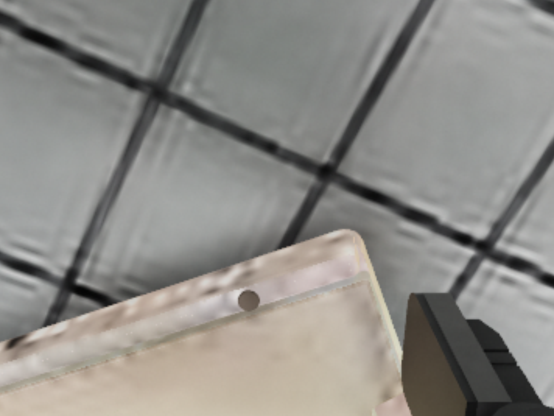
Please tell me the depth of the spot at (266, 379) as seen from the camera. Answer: 0.174 m
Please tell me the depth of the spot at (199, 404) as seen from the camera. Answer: 0.175 m
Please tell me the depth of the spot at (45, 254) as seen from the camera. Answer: 0.173 m
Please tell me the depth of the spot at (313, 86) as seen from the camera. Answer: 0.162 m
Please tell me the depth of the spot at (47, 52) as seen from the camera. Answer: 0.156 m
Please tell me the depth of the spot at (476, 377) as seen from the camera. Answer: 0.128 m
